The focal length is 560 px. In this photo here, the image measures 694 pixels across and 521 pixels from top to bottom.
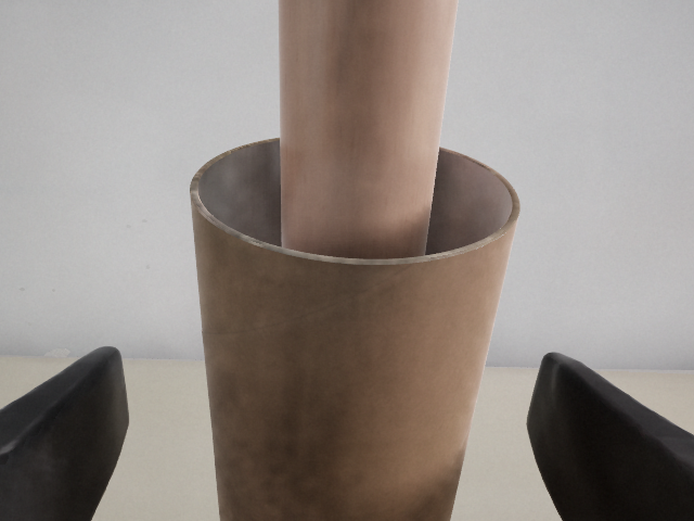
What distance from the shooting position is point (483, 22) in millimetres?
337

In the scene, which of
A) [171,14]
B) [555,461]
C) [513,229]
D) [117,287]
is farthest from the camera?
[117,287]

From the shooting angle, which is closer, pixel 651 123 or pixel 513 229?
pixel 513 229

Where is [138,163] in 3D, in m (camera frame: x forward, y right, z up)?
(0.377, -0.142, 0.066)

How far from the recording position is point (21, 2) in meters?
0.328

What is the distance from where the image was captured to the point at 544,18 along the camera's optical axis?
33.7 centimetres

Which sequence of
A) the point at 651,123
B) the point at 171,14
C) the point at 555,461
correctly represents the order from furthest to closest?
the point at 651,123 → the point at 171,14 → the point at 555,461

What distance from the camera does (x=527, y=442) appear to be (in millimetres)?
394

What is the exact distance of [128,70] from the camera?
0.348 meters

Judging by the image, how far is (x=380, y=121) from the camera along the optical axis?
2.97 inches

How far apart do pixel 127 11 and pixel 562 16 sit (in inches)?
10.30

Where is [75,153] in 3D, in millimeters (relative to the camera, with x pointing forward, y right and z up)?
(373, -183, 72)

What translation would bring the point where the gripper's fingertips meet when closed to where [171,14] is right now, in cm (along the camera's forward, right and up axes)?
(20.8, -10.1, 17.6)

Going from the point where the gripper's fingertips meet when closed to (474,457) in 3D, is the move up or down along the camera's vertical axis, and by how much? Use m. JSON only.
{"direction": "down", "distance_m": 0.106}

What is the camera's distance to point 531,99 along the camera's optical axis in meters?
0.360

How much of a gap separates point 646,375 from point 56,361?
1.593 ft

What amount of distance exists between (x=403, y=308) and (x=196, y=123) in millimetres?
328

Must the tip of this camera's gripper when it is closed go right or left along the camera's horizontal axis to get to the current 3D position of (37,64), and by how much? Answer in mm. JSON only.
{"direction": "left", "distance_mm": 189}

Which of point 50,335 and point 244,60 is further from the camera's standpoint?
point 50,335

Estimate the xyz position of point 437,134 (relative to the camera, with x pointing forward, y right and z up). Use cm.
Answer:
(8.3, 1.4, 1.9)

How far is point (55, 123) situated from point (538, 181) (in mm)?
327

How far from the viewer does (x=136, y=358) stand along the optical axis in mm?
455

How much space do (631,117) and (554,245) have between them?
100 mm

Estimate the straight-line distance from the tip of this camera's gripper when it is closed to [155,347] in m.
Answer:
0.362

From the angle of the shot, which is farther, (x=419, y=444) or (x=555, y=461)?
(x=555, y=461)

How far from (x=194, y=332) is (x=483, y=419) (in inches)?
9.17

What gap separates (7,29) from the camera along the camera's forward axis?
335 millimetres
